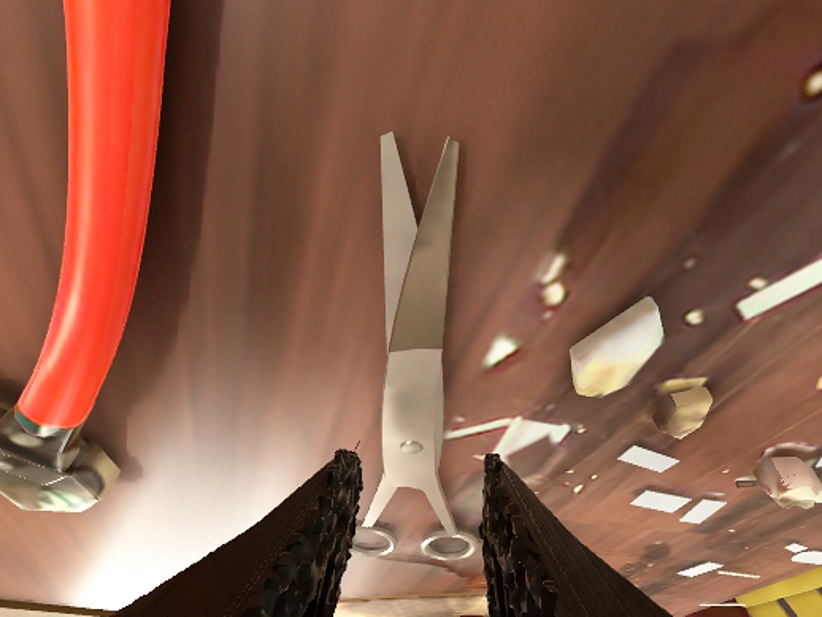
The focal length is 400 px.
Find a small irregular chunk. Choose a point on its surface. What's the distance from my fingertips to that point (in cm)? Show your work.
Where the fingertips would meet: at (420, 476), depth: about 9.6 cm
Small irregular chunk: at (786, 486), depth: about 12.6 cm
Ahead = object depth - fingertip depth = 12.6 - 9.6 = 3.0 cm
Right of the fingertips: about 11.4 cm
Down from the fingertips: about 1.6 cm
Straight-line distance = sqrt(ahead^2 + right^2 + down^2) = sqrt(3.0^2 + 11.4^2 + 1.6^2) = 11.9 cm
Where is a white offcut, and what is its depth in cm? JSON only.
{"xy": [662, 463], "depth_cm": 13.3}
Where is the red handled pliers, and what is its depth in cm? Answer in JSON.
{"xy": [113, 111], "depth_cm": 5.5}
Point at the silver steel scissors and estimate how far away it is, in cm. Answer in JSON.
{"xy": [403, 406], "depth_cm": 11.1}
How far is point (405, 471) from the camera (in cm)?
13.3
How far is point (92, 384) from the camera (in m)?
0.090
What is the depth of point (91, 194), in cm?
6.1
